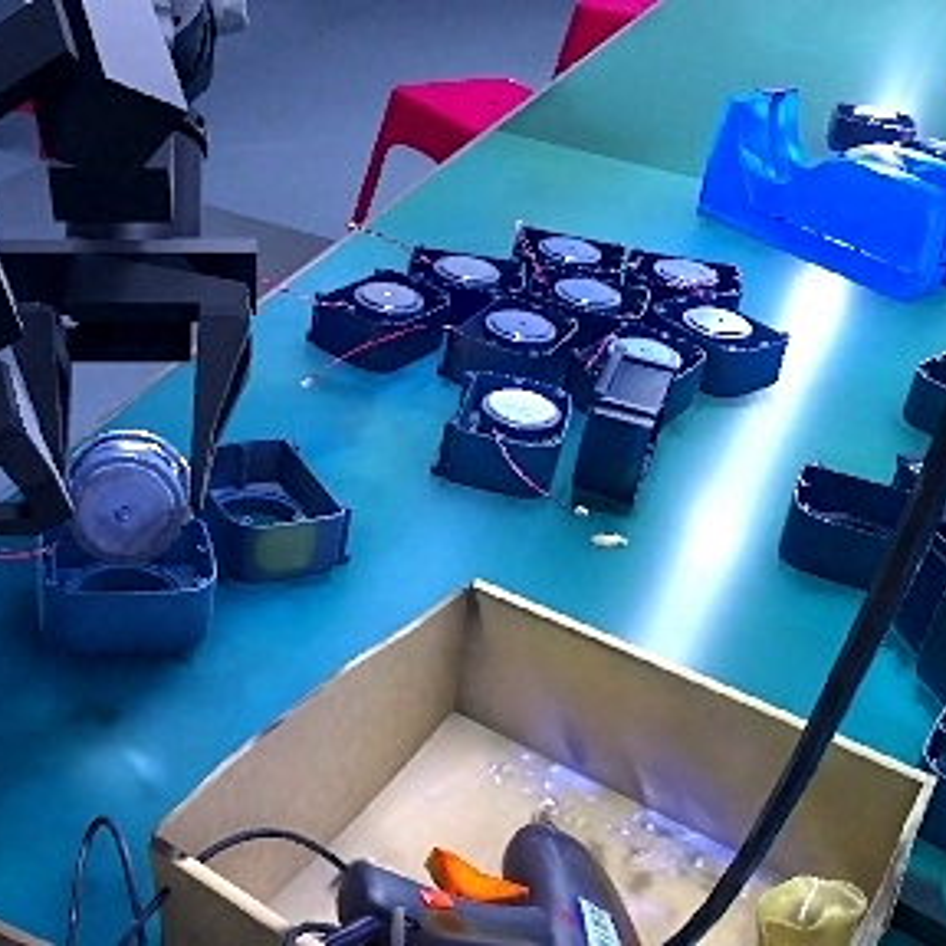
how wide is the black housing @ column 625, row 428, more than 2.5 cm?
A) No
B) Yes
B
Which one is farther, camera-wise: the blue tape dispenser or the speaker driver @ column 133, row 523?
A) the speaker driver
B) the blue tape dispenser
B
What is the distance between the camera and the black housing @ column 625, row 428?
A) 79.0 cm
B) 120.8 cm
A
